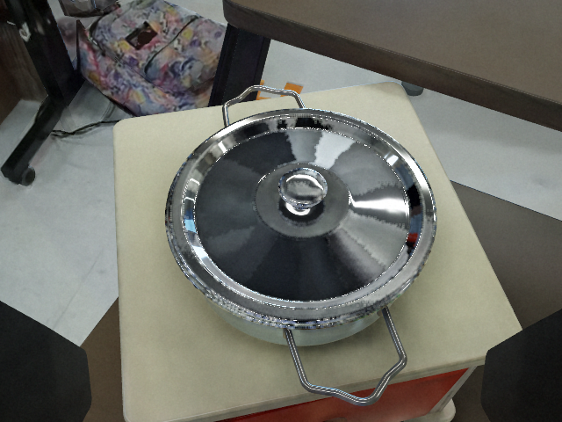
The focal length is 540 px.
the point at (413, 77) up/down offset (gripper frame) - up by 1.8 inches
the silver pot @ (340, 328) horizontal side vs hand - right
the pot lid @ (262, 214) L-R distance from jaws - left by 0.3 inches
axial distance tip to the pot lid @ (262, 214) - 3.8 inches
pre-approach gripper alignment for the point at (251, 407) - left by 0.4 inches / down by 2.4 inches
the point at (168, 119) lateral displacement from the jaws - left by 2.2 inches
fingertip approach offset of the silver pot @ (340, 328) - 3.1 inches
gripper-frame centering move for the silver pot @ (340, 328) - right by 0.8 inches / down by 1.3 inches
